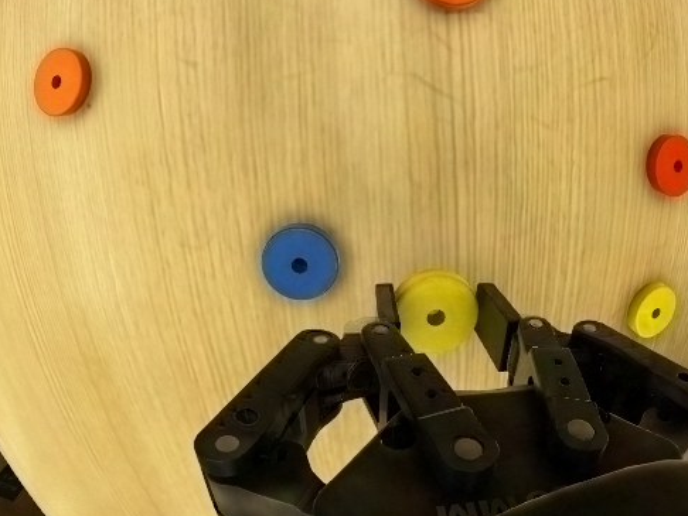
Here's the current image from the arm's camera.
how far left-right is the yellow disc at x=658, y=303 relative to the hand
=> Right: 155 millimeters
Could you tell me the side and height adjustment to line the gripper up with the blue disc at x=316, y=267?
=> Left: 51 millimeters, then up: 8 millimeters
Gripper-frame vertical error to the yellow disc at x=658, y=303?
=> Down: 24 millimeters
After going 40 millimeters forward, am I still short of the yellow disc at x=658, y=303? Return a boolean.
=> False
